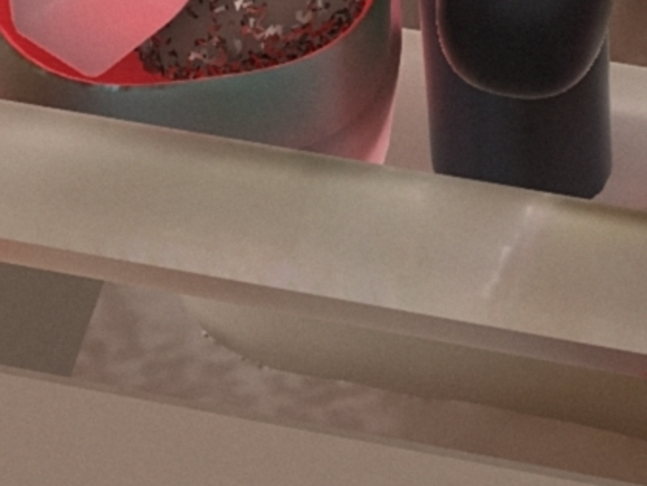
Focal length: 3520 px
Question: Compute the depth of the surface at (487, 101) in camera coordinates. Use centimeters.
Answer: The depth is 70.9 cm.

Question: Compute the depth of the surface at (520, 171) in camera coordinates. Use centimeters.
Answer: The depth is 71.6 cm.

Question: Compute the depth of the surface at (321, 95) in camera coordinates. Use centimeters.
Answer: The depth is 68.7 cm.

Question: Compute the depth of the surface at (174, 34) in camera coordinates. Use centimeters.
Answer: The depth is 69.8 cm.

